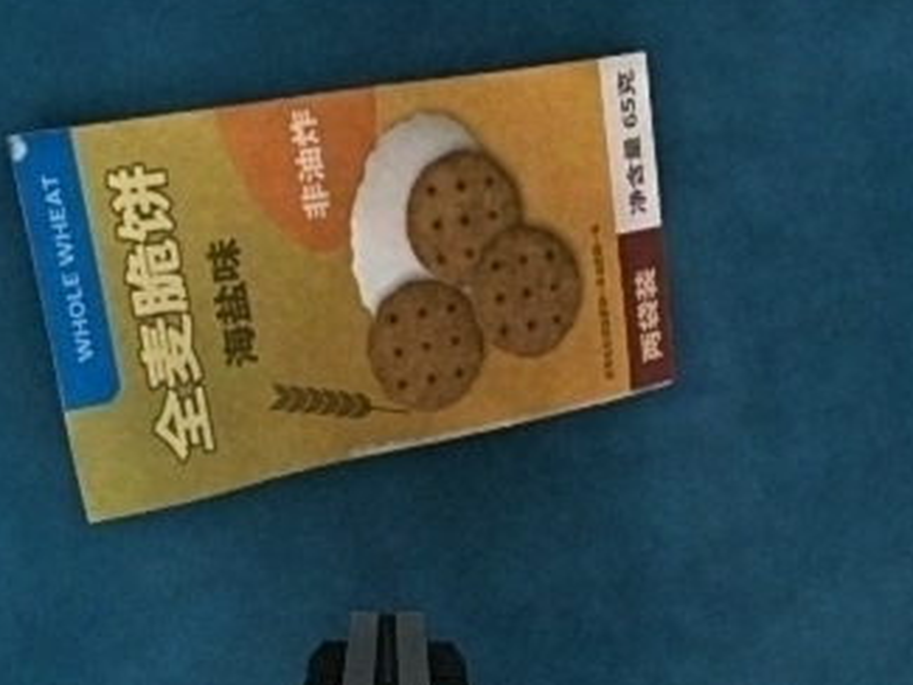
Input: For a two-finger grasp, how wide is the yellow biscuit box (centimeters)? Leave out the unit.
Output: 8.8
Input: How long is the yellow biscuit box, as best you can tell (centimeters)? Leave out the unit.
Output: 15.0
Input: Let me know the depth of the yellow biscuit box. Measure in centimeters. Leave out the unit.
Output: 20.8
